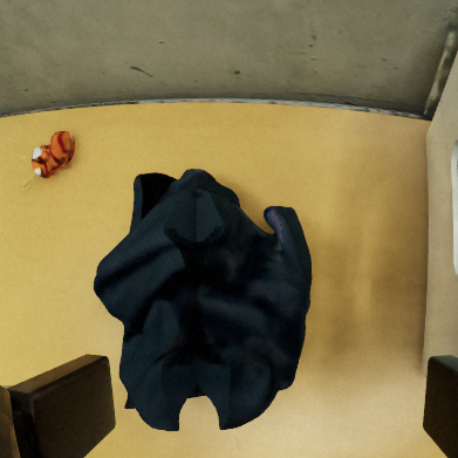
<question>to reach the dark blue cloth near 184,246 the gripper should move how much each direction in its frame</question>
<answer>left: 65 mm, up: 50 mm, forward: 162 mm</answer>
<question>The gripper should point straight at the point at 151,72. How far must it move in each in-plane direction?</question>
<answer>left: 142 mm, up: 258 mm</answer>
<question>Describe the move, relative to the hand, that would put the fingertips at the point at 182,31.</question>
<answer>left: 90 mm, up: 263 mm, forward: 197 mm</answer>
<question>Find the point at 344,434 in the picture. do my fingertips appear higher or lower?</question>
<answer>higher</answer>
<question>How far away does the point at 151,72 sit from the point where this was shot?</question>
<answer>about 377 mm</answer>
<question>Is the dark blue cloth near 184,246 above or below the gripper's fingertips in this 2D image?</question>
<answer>above</answer>
